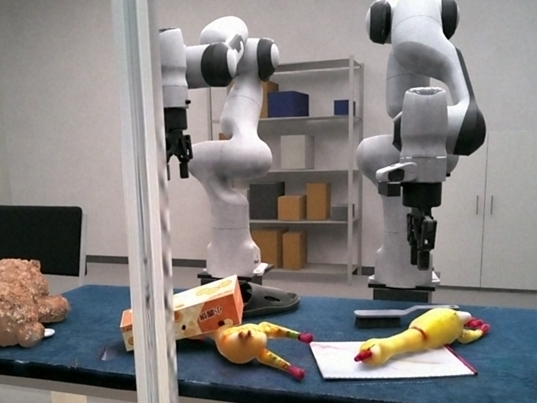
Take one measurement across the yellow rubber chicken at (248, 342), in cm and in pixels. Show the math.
True size: about 6.8 cm
Endpoints: (244, 362), (253, 324)
Size in pixels = sqrt((253 - 244)^2 + (362 - 324)^2) = 39 px
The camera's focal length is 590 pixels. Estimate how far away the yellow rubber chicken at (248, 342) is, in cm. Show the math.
Depth = focal length * true size / size in pixels = 590 * 6.8 / 39 = 102.9 cm
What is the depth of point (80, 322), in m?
1.29
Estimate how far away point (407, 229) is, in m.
1.24
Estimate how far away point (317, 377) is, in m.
0.94
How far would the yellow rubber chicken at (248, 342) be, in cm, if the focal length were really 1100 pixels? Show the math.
Depth = focal length * true size / size in pixels = 1100 * 6.8 / 39 = 191.8 cm
